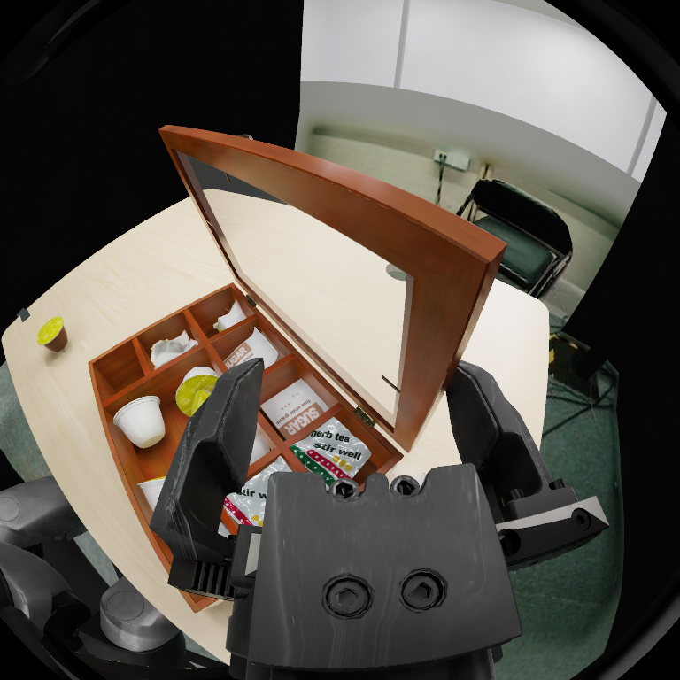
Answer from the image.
Along the viewing direction, how far away is the black folding chair at pixel [522, 252]?
(1) 0.237 m (2) 1.103 m (3) 0.110 m (4) 0.511 m
Answer: (2) 1.103 m
Depth comparison between pixel [424, 446] and the white tilted capsule at pixel [135, 423]: which is farther?
(1) the white tilted capsule at pixel [135, 423] (2) pixel [424, 446]
Answer: (2) pixel [424, 446]
Camera distance of pixel [330, 665]?
(1) 0.021 m (2) 0.010 m
Answer: (1) 0.021 m
Depth ordering question: pixel [243, 168] in front of pixel [140, 419] relative to the camera?
(1) Yes (2) No
Answer: (1) Yes
Does pixel [159, 369] fall at a range of less than 0.52 m from the camera?
(1) No (2) Yes
Answer: (2) Yes
